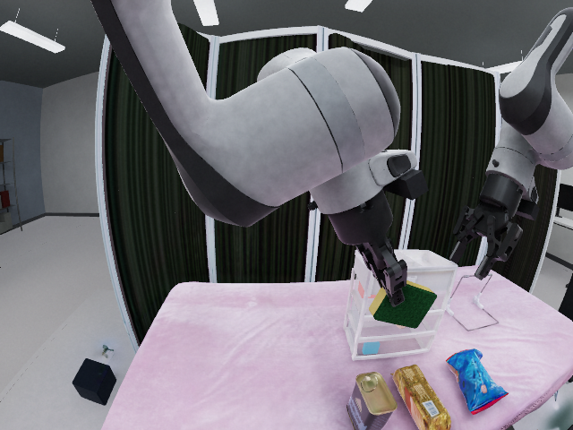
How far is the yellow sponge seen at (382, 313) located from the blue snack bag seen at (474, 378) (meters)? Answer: about 0.317 metres
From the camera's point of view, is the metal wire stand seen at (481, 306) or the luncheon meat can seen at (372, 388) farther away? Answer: the metal wire stand
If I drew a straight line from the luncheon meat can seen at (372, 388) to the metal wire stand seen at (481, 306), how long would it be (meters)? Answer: about 0.603 metres
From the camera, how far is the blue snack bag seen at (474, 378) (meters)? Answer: about 0.349 metres
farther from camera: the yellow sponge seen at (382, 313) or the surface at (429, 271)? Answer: the surface at (429, 271)
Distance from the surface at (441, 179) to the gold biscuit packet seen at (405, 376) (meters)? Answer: about 1.053 metres
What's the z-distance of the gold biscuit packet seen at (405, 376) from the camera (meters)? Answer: about 0.402 metres
